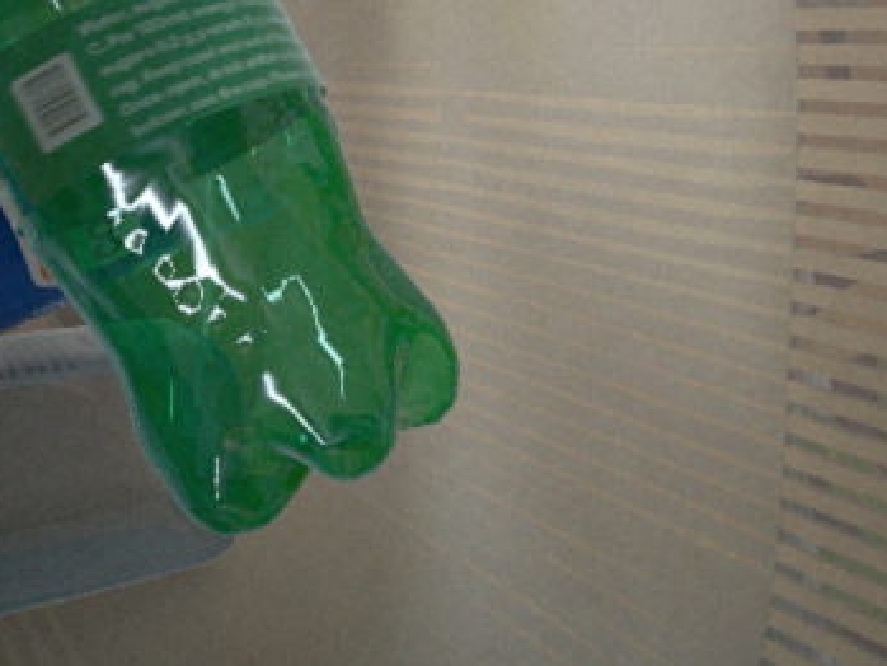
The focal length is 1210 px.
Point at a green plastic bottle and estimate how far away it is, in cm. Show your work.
Location: (209, 288)
Edges: (12, 223), (312, 61)
Size in the image = √((312 - 12)² + (223 - 61)²) = 341 px
Physical size ≈ 5.9 cm
Distance = focal length · physical size / size in the image = 1210 · 5.9 / 341 = 20.9 cm
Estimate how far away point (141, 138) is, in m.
0.202
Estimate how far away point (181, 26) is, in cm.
20.8
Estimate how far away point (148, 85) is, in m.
0.203
